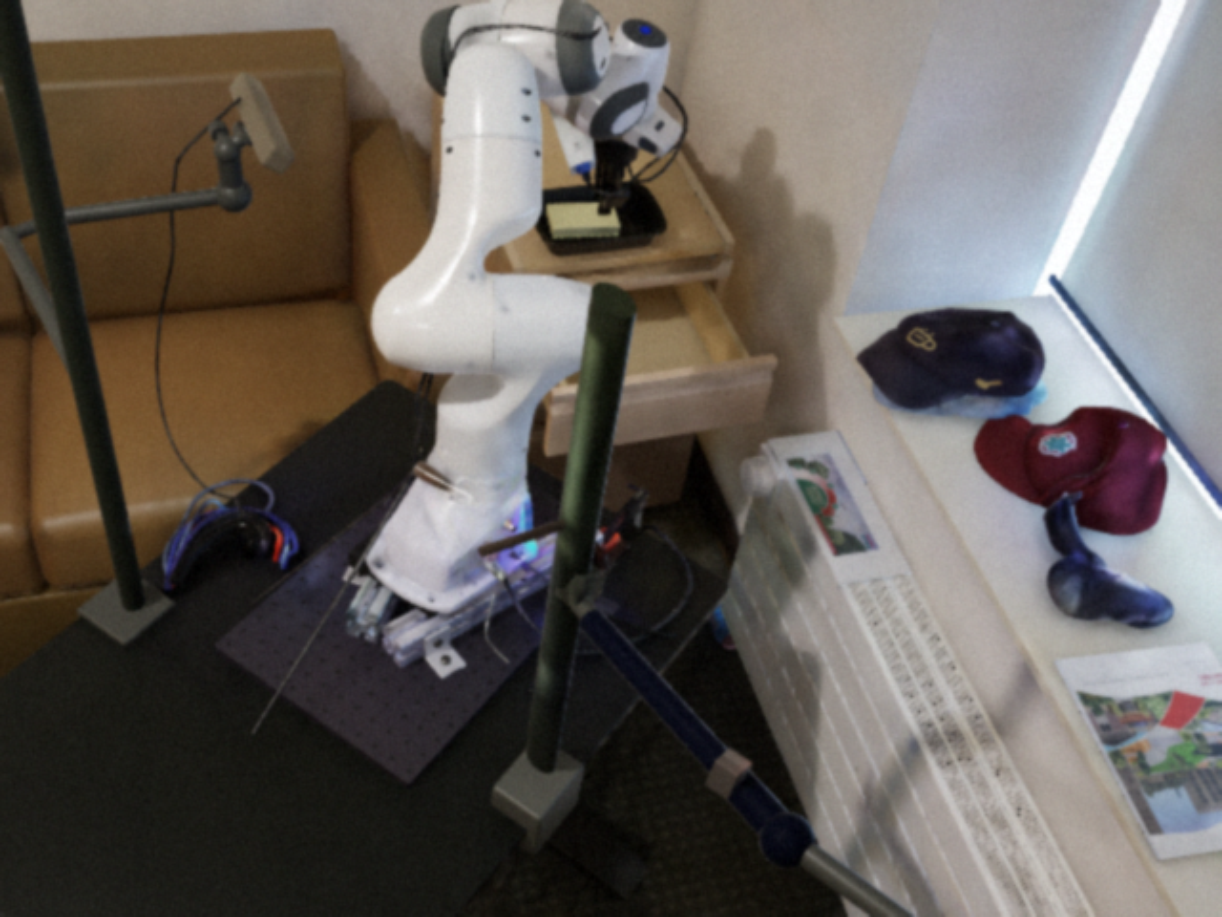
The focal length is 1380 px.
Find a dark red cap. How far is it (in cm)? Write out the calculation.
Pixel: (1106, 467)
Edge pixels: (985, 470), (1168, 470)
Apparent size = 1168 − 985 = 183 px
True size ≈ 24.7 cm
Depth = focal length × true size ÷ apparent size = 1380 × 24.7 ÷ 183 = 186.3 cm
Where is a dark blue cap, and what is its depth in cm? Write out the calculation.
Pixel: (902, 362)
Edge pixels: (863, 367), (1042, 344)
Apparent size = √((1042 − 863)² + (367 − 344)²) = 180 px
True size ≈ 26.8 cm
Depth = focal length × true size ÷ apparent size = 1380 × 26.8 ÷ 180 = 205.5 cm
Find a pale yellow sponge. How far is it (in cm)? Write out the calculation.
Pixel: (573, 224)
Edge pixels: (548, 220), (618, 220)
Apparent size = 618 − 548 = 70 px
True size ≈ 11.8 cm
Depth = focal length × true size ÷ apparent size = 1380 × 11.8 ÷ 70 = 232.6 cm
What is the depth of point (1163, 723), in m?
1.718
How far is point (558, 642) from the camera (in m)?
1.395
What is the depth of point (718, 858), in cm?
238.3
